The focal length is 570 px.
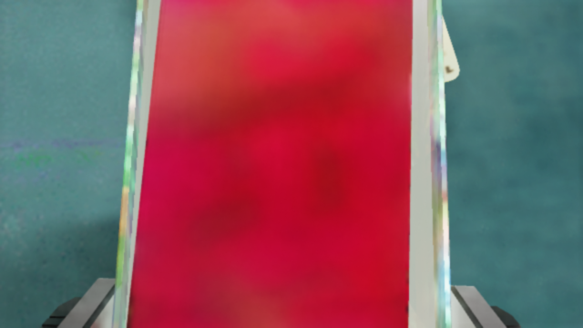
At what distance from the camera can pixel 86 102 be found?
25.2 cm

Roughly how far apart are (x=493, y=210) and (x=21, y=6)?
234mm

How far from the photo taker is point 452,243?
0.256 meters

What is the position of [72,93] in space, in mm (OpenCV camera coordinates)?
(-97, -31, 252)

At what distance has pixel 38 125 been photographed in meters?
0.248

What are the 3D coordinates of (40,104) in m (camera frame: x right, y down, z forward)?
(-0.110, -0.026, 0.250)

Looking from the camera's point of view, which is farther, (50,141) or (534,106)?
(534,106)

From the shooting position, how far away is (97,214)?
0.241 metres

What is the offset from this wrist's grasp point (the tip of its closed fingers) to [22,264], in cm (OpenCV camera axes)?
(-10.9, 0.2, 8.2)

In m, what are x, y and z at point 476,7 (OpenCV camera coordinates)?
(0.093, -0.078, 0.286)

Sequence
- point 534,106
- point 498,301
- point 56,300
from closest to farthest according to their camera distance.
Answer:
point 56,300 → point 498,301 → point 534,106

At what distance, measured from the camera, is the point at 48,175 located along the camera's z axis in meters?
0.243

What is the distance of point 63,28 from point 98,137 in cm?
5.4

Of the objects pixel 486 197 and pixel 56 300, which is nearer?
pixel 56 300

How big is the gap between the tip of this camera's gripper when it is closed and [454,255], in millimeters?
127

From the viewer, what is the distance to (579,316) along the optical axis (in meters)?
0.254

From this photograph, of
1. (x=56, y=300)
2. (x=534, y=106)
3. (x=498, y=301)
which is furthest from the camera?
(x=534, y=106)

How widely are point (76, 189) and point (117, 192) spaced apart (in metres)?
0.017

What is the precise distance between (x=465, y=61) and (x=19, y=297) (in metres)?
0.225

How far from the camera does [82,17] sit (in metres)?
0.261

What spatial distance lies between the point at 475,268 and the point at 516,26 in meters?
0.123

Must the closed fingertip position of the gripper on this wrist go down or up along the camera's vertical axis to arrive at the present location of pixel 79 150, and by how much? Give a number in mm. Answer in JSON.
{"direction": "up", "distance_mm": 44}

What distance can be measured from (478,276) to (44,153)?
7.76 inches

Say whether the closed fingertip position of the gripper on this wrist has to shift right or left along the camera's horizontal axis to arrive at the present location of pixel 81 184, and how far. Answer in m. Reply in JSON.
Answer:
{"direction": "left", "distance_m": 0.088}

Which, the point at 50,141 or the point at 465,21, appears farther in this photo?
the point at 465,21

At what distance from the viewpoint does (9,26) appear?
25.6 cm

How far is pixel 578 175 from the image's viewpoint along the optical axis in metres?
0.270
